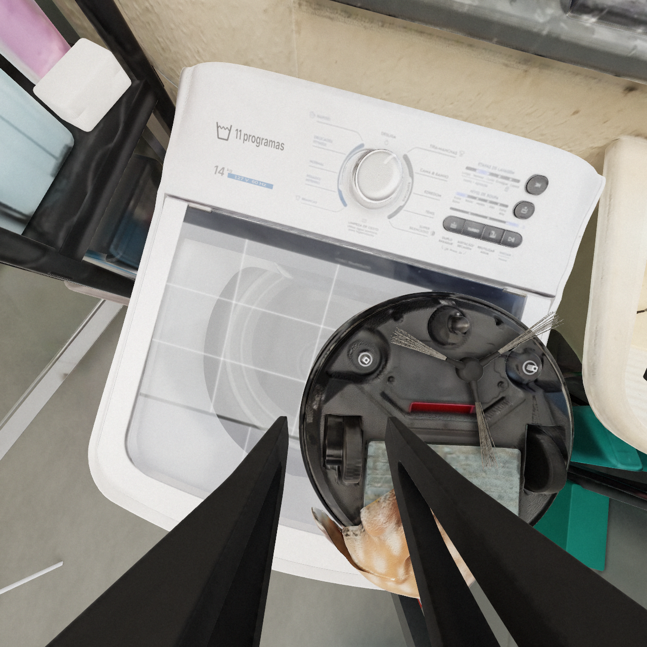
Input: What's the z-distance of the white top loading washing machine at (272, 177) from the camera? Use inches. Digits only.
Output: 11.0
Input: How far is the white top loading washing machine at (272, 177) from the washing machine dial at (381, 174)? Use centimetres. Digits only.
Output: 14.3
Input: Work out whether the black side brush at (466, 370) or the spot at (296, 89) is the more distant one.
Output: spot at (296, 89)
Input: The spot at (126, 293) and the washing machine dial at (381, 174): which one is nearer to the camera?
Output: washing machine dial at (381, 174)
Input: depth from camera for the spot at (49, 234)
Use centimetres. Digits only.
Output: 24.5
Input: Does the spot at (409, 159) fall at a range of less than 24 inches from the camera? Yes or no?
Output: yes
